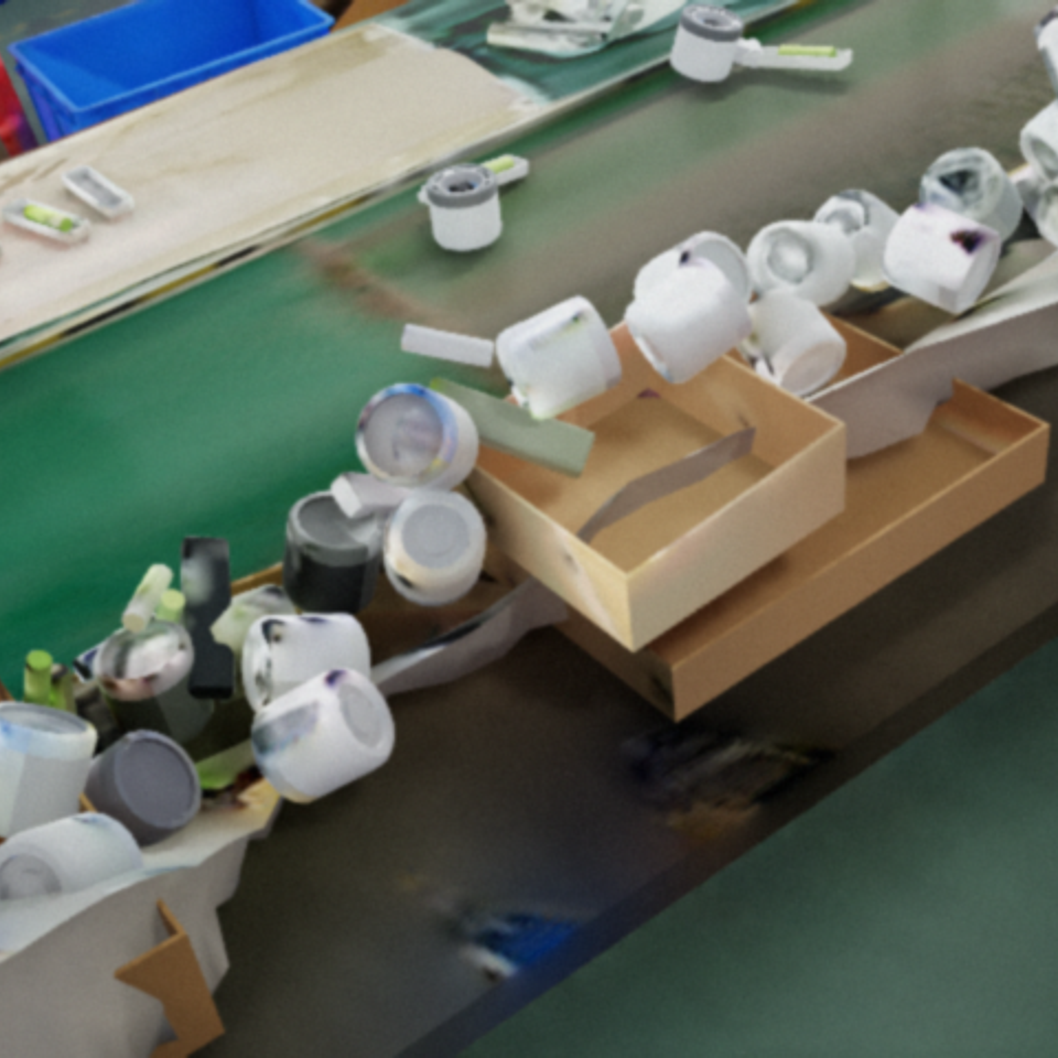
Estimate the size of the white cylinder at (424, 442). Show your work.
Physical size ≈ 7.3 cm
Endpoints: (359, 416), (474, 462)
Apparent size = √((474 - 359)² + (462 - 416)²) = 124 px
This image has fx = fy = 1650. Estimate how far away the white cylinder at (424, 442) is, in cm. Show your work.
Depth = focal length × physical size / apparent size = 1650 × 7.3 / 124 = 97.1 cm
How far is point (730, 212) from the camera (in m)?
1.36
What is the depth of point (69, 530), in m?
1.16
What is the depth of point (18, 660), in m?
1.06
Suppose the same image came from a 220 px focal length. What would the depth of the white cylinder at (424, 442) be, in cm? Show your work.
Depth = focal length × physical size / apparent size = 220 × 7.3 / 124 = 13.0 cm
